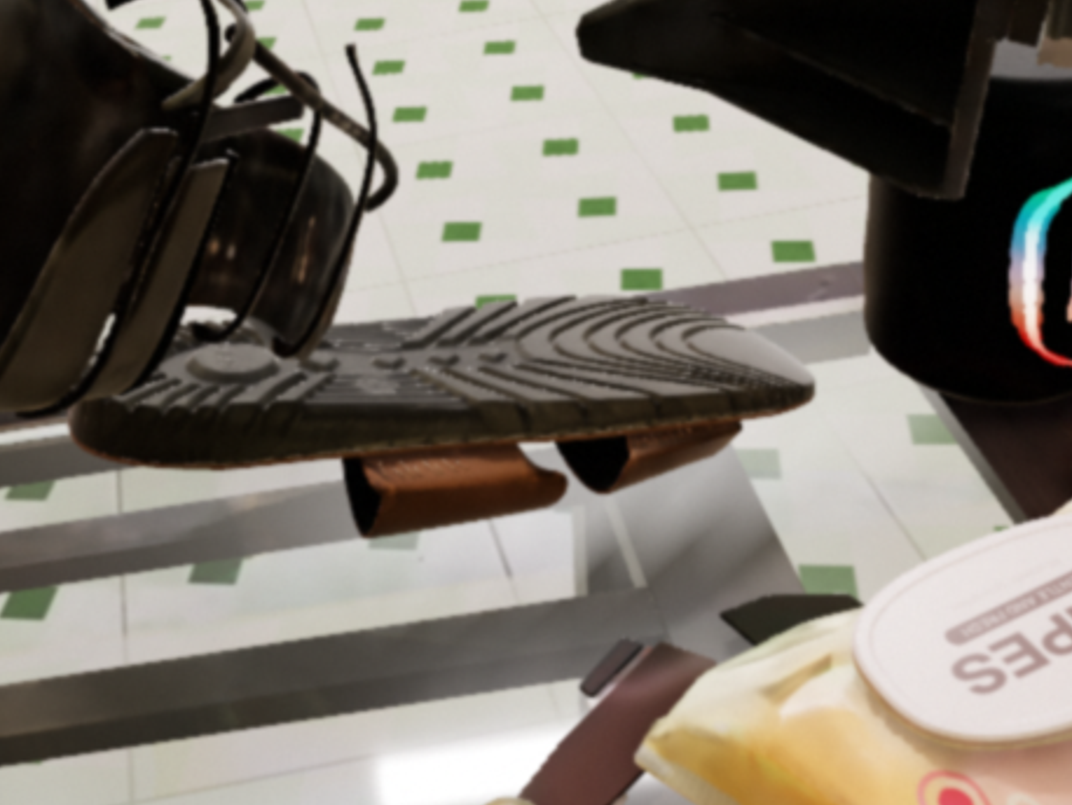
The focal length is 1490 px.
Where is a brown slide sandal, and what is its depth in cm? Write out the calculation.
Pixel: (232, 401)
Opposite edges: (77, 444), (814, 392)
Size in the image = √((814 - 77)² + (444 - 392)²) = 739 px
Physical size ≈ 26.1 cm
Distance = focal length · physical size / size in the image = 1490 · 26.1 / 739 = 52.6 cm
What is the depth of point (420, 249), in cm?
155.6
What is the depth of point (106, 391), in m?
0.294
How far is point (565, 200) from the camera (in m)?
1.600
